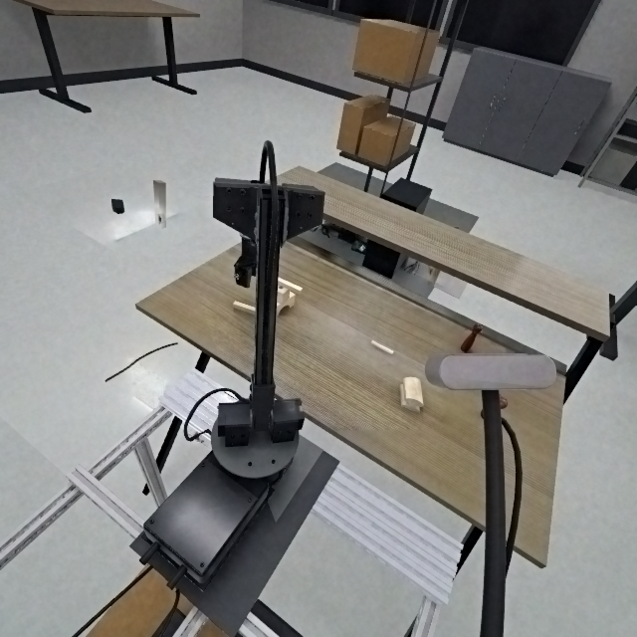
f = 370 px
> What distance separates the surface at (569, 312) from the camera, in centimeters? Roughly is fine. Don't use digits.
seventy-one centimetres
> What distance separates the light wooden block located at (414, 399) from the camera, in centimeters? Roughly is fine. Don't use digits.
sixty-three centimetres
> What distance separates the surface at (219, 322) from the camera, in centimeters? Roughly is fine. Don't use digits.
seventy-three centimetres
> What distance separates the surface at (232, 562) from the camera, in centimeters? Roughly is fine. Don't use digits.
forty-five centimetres
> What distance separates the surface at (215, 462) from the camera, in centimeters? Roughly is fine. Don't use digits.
forty-seven centimetres
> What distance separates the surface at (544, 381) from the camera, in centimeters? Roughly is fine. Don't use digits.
twenty-six centimetres
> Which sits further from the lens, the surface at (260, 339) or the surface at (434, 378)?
the surface at (260, 339)
